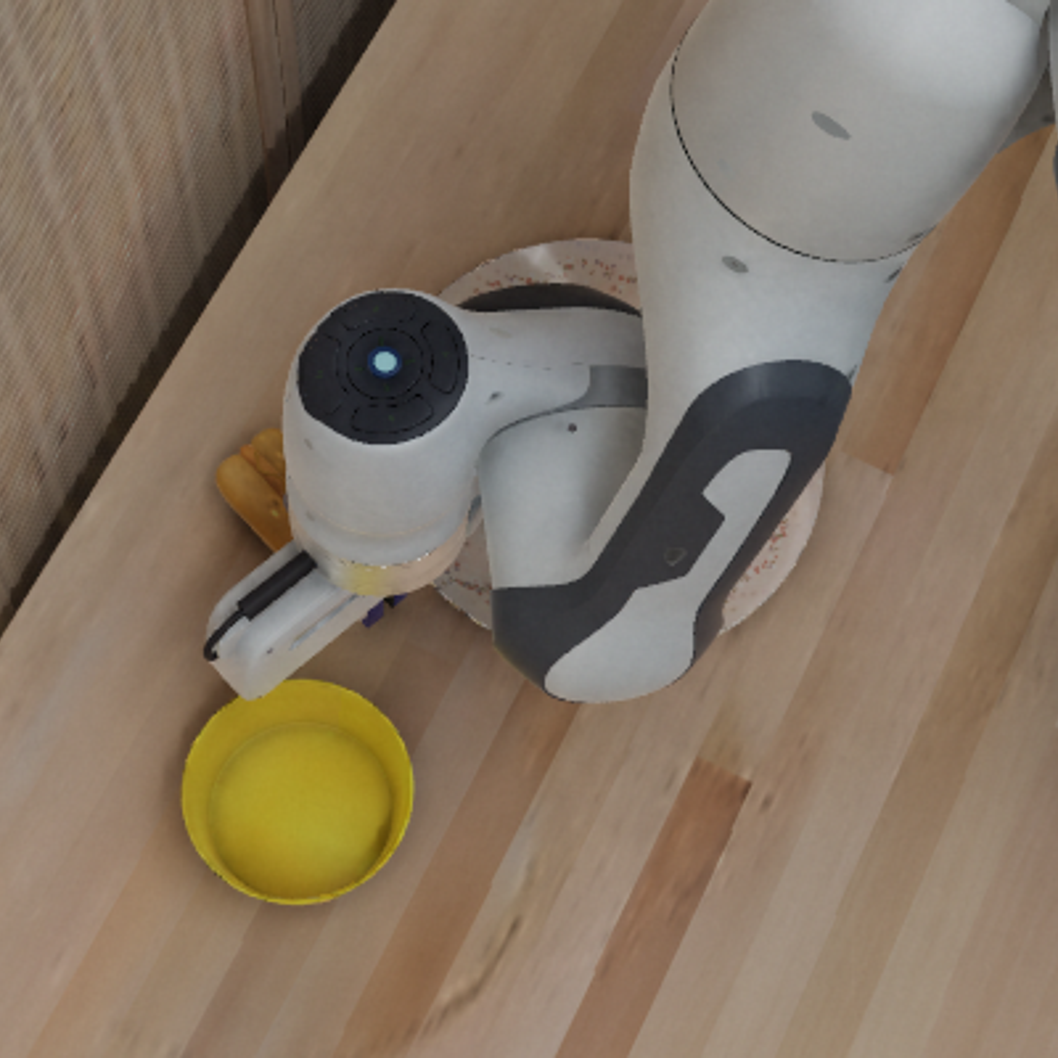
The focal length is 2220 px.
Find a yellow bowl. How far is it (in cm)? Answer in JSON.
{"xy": [289, 834], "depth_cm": 116.4}
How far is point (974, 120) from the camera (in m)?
0.692
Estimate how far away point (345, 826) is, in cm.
116.8
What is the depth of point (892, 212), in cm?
72.8
